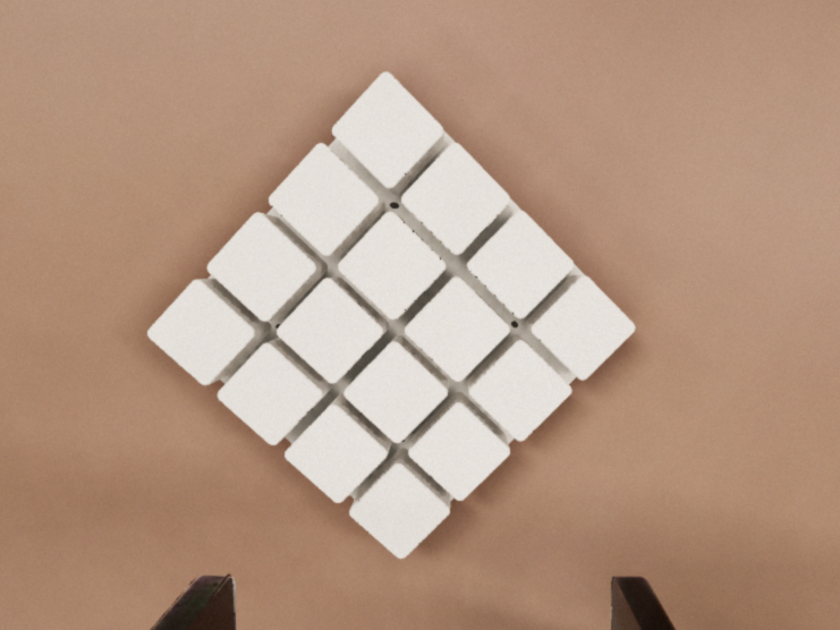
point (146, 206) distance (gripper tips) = 18 cm.
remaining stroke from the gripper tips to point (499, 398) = 8 cm.
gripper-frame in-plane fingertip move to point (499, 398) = Right 2 cm, up 3 cm.
